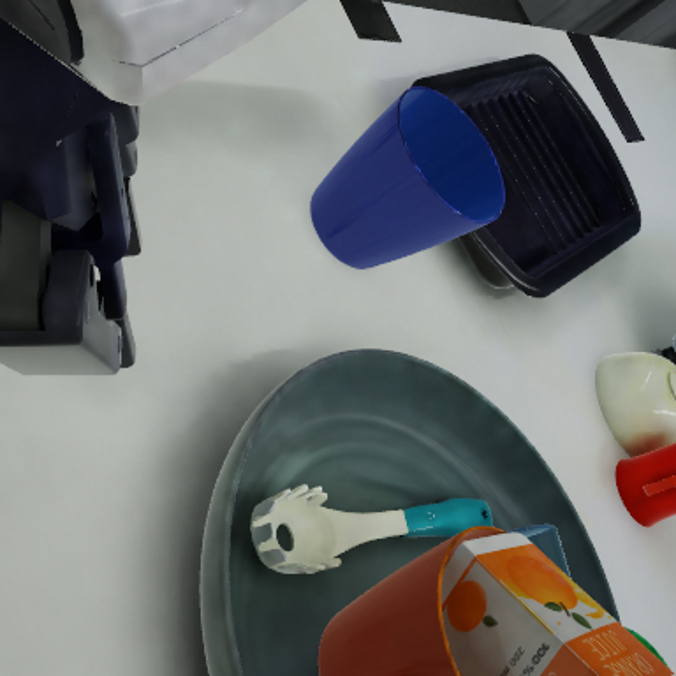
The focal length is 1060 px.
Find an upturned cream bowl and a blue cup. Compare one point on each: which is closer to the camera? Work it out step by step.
Upturned cream bowl: at (639, 395), depth ≈ 67.2 cm
Blue cup: at (449, 168), depth ≈ 56.5 cm
Compare the depths: 56.5 < 67.2
Answer: blue cup
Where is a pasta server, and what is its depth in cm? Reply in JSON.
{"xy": [310, 539], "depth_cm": 44.8}
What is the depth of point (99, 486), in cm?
39.9
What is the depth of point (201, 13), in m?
0.143
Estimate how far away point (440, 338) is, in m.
0.593
